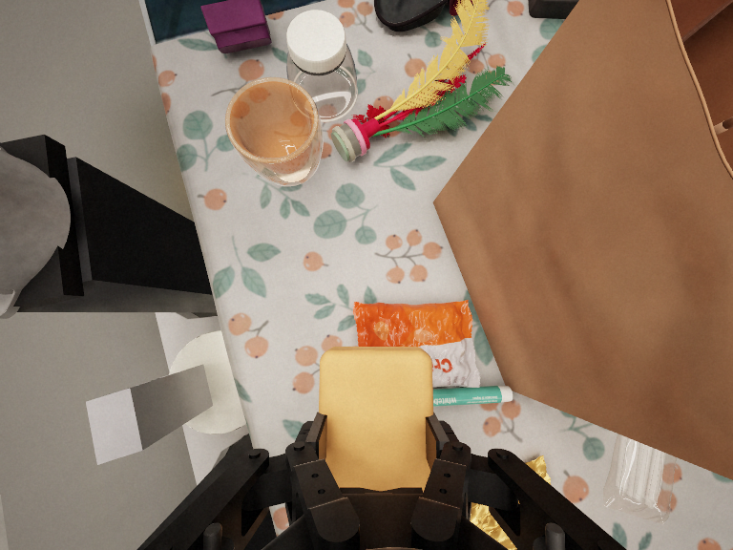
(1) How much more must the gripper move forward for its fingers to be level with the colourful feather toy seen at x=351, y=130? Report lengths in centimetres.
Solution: 11.2cm more.
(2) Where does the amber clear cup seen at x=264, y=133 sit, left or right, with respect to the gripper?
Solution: For the amber clear cup seen at x=264, y=133, it's left.
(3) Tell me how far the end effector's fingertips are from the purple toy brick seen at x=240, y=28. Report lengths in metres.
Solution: 0.405m.
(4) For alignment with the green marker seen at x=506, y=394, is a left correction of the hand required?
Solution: Nope
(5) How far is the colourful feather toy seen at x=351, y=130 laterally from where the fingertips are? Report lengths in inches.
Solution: Something like 0.8in to the left.
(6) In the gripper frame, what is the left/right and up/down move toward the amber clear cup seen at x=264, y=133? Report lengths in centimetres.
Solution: To line the gripper up with the amber clear cup seen at x=264, y=133 in its own frame, it should move 10.8cm to the left and 23.9cm up.
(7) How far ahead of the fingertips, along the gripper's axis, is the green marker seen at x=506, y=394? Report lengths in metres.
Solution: Close to 0.112m.
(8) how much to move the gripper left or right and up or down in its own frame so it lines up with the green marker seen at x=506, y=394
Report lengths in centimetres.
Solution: In the gripper frame, pointing the fingers straight at the green marker seen at x=506, y=394 calls for a shift of 13.0cm to the right and 2.0cm down.
